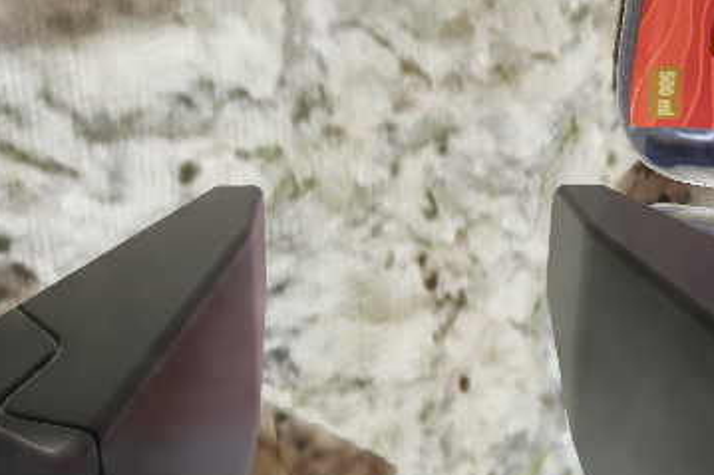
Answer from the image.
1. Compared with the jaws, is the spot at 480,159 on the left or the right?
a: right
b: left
a
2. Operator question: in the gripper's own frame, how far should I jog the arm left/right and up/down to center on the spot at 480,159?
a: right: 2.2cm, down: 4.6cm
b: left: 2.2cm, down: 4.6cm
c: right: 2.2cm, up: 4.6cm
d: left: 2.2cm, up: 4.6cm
a
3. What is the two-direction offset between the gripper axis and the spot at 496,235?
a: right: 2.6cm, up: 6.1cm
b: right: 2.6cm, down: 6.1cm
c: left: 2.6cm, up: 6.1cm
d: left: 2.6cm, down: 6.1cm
b
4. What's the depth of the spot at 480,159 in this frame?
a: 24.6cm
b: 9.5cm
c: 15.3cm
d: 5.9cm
a
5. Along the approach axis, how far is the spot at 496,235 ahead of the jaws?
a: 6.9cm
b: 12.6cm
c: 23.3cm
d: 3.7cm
b
